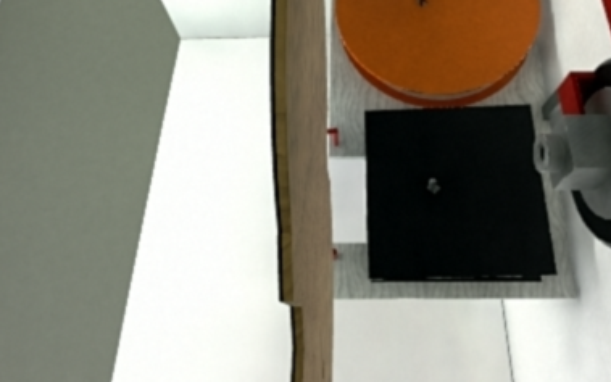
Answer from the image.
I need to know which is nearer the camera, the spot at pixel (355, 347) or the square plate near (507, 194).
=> The square plate near (507, 194)
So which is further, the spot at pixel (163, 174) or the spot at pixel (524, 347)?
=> The spot at pixel (163, 174)
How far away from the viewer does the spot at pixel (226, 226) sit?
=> 66.4 cm
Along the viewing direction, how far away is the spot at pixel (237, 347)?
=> 60.7 cm
